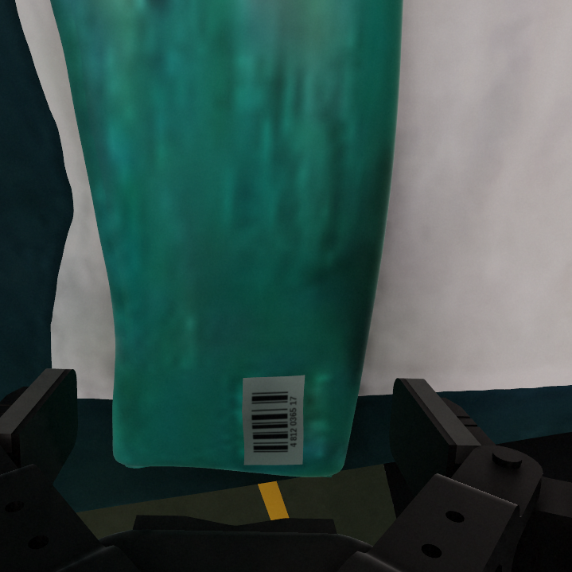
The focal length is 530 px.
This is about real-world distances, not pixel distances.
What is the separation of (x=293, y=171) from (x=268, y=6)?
42 millimetres

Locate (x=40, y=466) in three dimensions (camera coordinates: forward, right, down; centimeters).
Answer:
(11.5, -5.4, 4.0)

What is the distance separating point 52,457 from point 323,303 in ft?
0.28

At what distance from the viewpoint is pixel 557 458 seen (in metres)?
0.34

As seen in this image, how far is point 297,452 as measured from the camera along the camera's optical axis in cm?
19.3

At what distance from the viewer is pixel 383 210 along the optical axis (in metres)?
0.15

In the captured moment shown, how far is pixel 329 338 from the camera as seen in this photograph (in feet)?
0.55

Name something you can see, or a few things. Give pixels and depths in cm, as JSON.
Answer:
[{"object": "teal wet wipes pack", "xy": [191, 106], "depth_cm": 13.5}]

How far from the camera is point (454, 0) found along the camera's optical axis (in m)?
0.16

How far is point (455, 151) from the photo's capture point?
183mm

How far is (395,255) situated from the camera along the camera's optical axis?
0.20 m

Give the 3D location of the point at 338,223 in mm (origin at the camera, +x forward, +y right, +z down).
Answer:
(151, 15, -18)

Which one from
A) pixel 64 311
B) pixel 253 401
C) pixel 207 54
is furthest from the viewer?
pixel 64 311

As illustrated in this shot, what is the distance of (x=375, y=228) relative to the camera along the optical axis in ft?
0.51

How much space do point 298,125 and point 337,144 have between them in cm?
1.2

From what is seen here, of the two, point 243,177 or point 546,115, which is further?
point 546,115

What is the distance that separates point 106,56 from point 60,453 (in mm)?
100

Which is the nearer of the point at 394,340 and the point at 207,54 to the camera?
the point at 207,54
